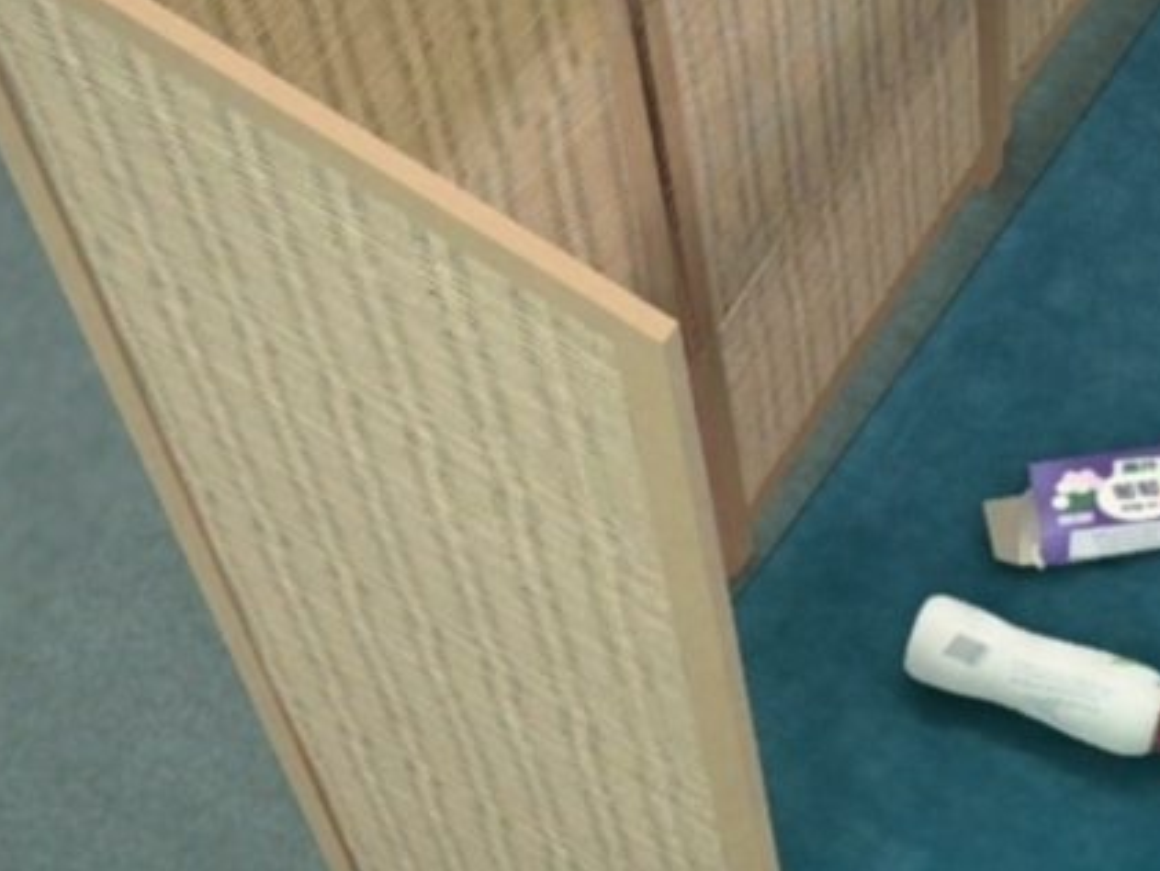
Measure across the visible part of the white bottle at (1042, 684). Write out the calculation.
Actual size ~ 5.7 cm
Endpoints: (1032, 716), (1058, 639)
Apparent size = sqrt((1058 - 1032)**2 + (716 - 639)**2) = 81 px
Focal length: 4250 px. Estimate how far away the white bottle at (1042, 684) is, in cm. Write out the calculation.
Distance from the camera = focal length * actual size / apparent size = 4250 * 5.7 / 81 = 299.1 cm
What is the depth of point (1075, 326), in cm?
315.9
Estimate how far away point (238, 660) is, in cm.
316.7
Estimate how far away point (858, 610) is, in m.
3.08
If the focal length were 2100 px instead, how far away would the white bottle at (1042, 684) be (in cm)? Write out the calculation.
Distance from the camera = focal length * actual size / apparent size = 2100 * 5.7 / 81 = 147.8 cm
